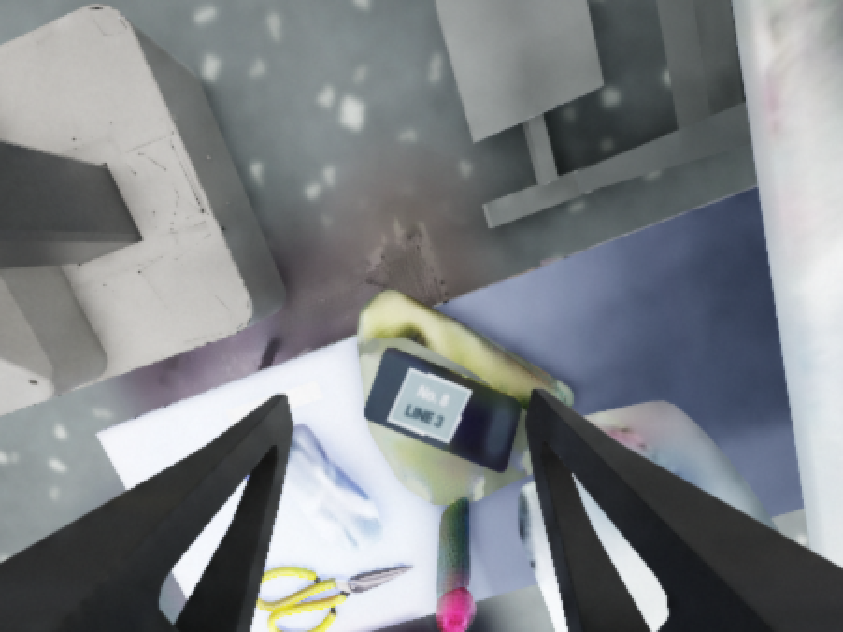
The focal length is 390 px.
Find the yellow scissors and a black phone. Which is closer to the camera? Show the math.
Yellow scissors: pixel (283, 604), depth ≈ 45.5 cm
Black phone: pixel (408, 389), depth ≈ 37.8 cm
Depths: 37.8 < 45.5
Closer to the camera: black phone
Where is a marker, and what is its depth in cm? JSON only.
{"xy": [455, 552], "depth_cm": 41.8}
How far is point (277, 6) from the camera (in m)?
0.752
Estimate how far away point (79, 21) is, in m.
0.558
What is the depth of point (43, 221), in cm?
46.7
